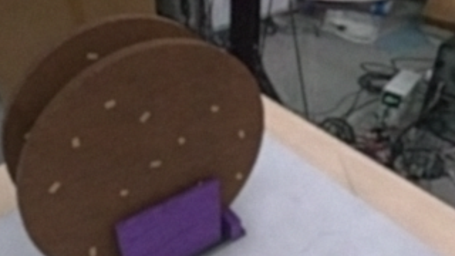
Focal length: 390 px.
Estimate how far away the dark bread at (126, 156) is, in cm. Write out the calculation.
Actual size ~ 16.2 cm
Edge pixels: (21, 217), (256, 82)
Apparent size = sqrt((256 - 21)**2 + (217 - 82)**2) = 271 px
Distance from the camera = focal length * actual size / apparent size = 390 * 16.2 / 271 = 23.3 cm
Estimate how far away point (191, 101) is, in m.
0.24
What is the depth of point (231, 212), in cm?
31.2
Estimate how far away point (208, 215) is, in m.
0.29
